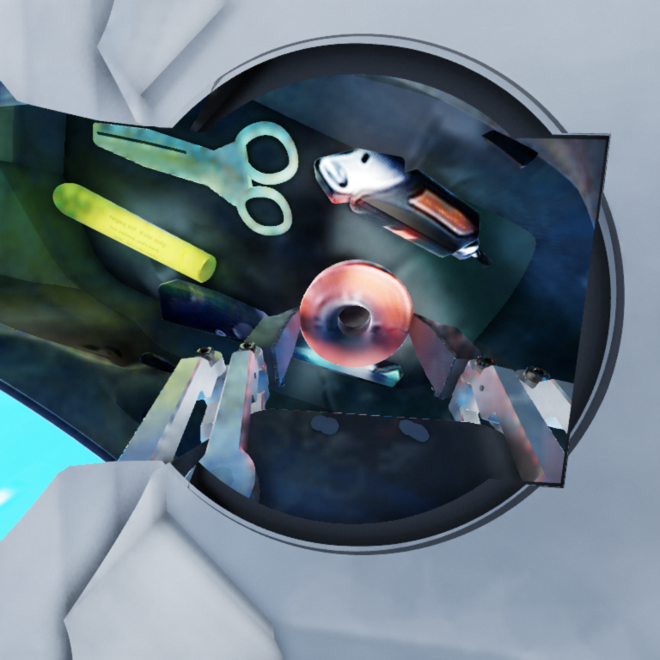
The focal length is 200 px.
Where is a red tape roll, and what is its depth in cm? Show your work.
Position in the image: (346, 347)
Opposite edges: (317, 275), (394, 353)
Span in the image = √((394 - 317)² + (353 - 275)²) = 110 px
Physical span ≈ 6.8 cm
Distance from the camera = focal length × physical span / span in the image = 200 × 6.8 / 110 = 12.4 cm
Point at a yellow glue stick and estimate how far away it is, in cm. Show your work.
Position in the image: (132, 237)
Opposite edges: (150, 256), (163, 229)
Span in the image = √((163 - 150)² + (256 - 229)²) = 30 px
Physical span ≈ 2.4 cm
Distance from the camera = focal length × physical span / span in the image = 200 × 2.4 / 30 = 16.0 cm
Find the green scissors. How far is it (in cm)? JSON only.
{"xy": [234, 180], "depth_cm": 14.6}
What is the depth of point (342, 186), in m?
0.13
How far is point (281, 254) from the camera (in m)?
0.17
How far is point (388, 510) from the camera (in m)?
0.03
